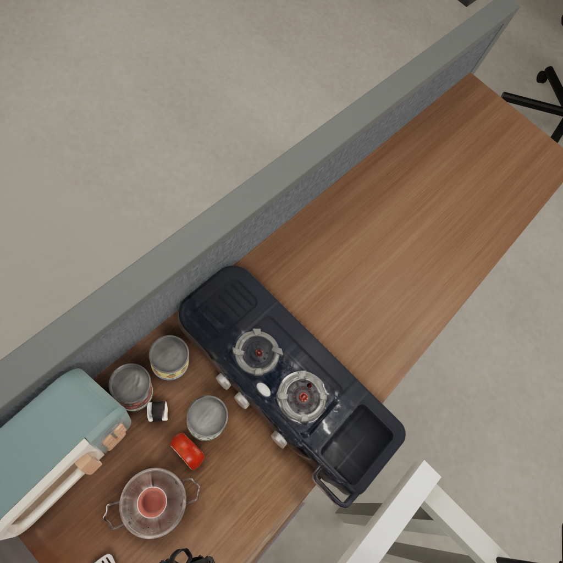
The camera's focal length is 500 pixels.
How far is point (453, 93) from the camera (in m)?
1.28
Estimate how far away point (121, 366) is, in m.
0.78
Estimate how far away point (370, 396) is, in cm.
86.7
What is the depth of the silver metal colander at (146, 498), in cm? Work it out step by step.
Physical size ≈ 9.7 cm
Endpoints: (128, 482), (176, 525)
Apparent size = √((176 − 128)² + (525 − 482)²) = 64 px
Distance from the camera = focal length × physical size ÷ apparent size = 500 × 9.7 ÷ 64 = 75.8 cm
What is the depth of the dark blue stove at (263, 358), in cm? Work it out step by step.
Physical size ≈ 44.0 cm
Endpoints: (194, 289), (378, 473)
Apparent size = √((378 − 194)² + (473 − 289)²) = 260 px
Distance from the camera = focal length × physical size ÷ apparent size = 500 × 44.0 ÷ 260 = 84.6 cm
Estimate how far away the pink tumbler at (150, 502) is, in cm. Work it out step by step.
Physical size ≈ 4.3 cm
Endpoints: (137, 502), (167, 502)
Apparent size = 167 − 137 = 30 px
Distance from the camera = focal length × physical size ÷ apparent size = 500 × 4.3 ÷ 30 = 71.7 cm
